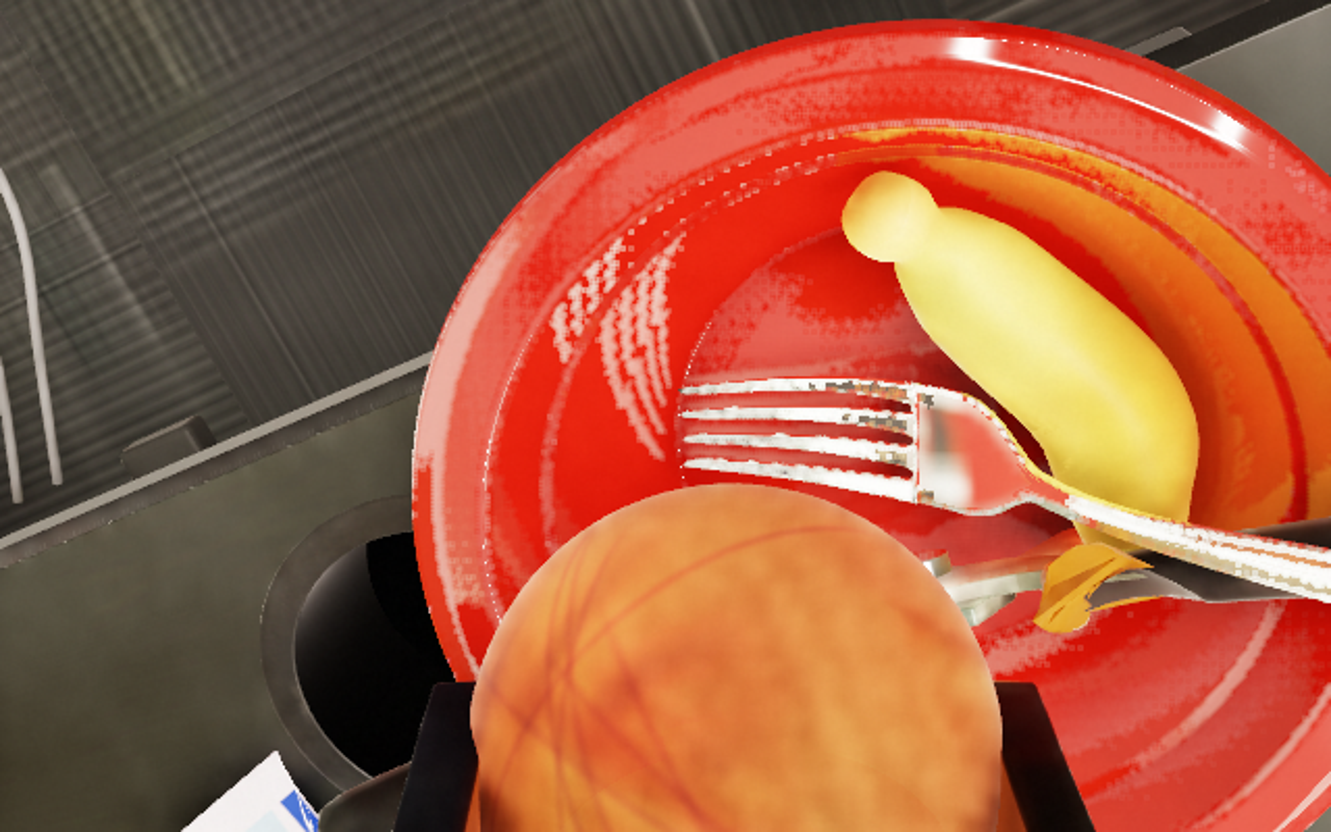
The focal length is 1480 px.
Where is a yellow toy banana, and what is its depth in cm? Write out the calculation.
Location: (1015, 342)
Edge pixels: (982, 388), (1094, 289)
Apparent size = sqrt((1094 - 982)^2 + (388 - 289)^2) = 149 px
Real size: about 2.6 cm
Distance from the camera = focal length * real size / apparent size = 1480 * 2.6 / 149 = 25.8 cm
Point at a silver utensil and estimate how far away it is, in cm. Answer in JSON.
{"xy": [995, 466], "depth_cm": 27.0}
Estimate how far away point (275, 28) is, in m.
1.040
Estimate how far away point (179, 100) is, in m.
1.072
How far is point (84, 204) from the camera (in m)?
1.115
